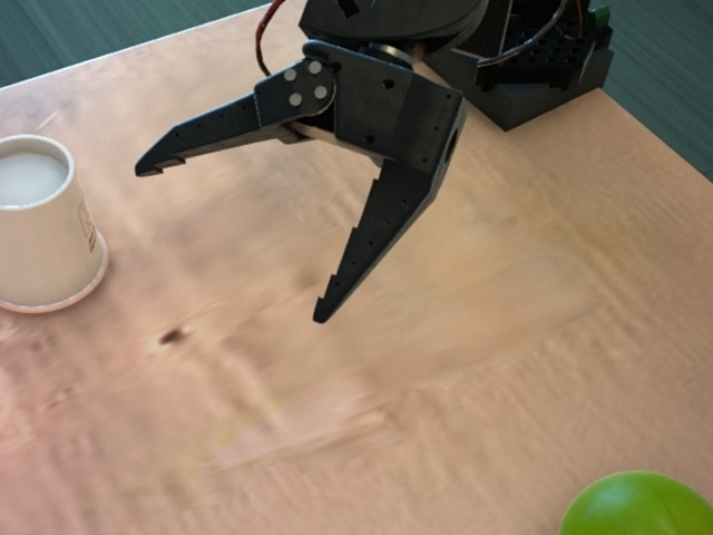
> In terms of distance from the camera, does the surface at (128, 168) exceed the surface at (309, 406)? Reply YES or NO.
YES
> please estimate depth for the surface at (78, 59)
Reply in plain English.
The estimated depth of the surface at (78, 59) from the camera is 172.6 centimetres.
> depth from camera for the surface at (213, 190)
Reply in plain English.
The surface at (213, 190) lies at roughly 52.0 centimetres from the camera.
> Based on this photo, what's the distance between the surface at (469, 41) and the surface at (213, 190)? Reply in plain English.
The actual distance between the surface at (469, 41) and the surface at (213, 190) is close to 15.3 centimetres.
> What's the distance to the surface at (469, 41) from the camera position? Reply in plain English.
The estimated depth of the surface at (469, 41) from the camera is 52.8 centimetres.
